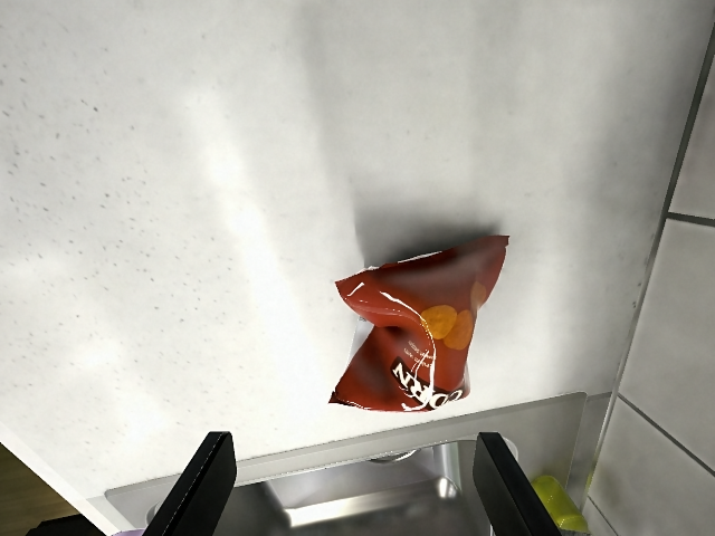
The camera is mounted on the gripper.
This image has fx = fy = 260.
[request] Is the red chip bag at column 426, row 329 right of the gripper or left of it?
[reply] My answer: right.
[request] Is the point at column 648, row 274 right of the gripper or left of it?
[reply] My answer: right.
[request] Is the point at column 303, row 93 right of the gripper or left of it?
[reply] My answer: left.
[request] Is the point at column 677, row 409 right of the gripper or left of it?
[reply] My answer: right.
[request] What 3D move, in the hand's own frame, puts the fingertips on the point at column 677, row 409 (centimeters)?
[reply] Measured from the fingertips in gripper coordinates, the point at column 677, row 409 lies 28.5 cm to the right, 9.2 cm down and 10.7 cm forward.
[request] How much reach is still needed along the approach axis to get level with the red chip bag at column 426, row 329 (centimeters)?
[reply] Still 6.2 cm.
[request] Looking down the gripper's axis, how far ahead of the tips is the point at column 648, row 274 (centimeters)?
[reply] I'd say 13.7 cm.
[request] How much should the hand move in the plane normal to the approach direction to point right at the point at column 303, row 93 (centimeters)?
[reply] You'd move 3.2 cm to the left and 15.1 cm up.
